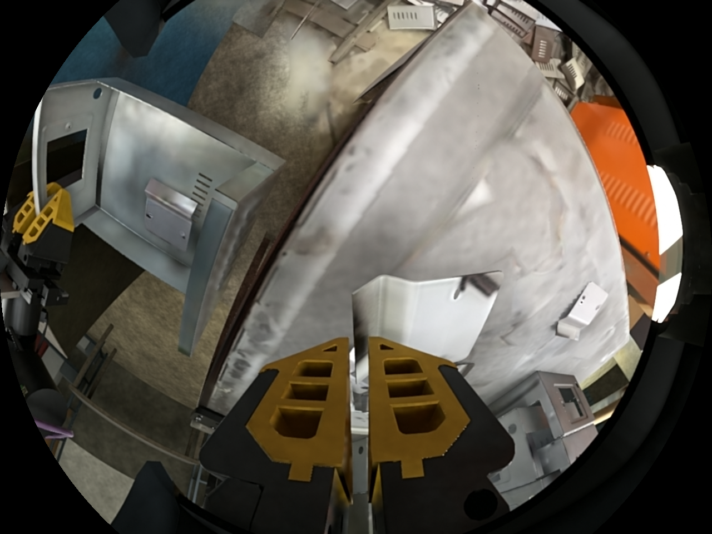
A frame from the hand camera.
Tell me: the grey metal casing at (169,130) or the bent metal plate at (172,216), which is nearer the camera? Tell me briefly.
The grey metal casing, by the look of it.
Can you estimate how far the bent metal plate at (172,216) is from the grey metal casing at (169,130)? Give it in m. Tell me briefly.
Around 0.081m, point to point.
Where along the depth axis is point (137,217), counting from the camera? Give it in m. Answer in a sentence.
The camera is 0.185m from point (137,217).
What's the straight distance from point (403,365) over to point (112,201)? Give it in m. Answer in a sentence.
I'd say 0.320m.
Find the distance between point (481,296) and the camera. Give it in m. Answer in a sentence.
It's 0.090m away.
